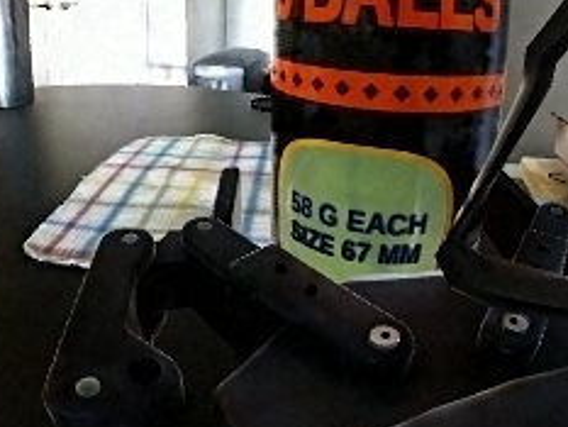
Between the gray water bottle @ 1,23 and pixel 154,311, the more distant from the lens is the gray water bottle @ 1,23.
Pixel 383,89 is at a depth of 4 inches.
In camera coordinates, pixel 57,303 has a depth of 10 inches.
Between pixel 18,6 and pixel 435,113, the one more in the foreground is pixel 435,113.
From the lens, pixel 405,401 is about 3 inches away.
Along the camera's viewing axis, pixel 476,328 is 3 inches out.
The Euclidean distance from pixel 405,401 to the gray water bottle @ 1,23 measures 31 inches.
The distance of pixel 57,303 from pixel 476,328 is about 10 inches.
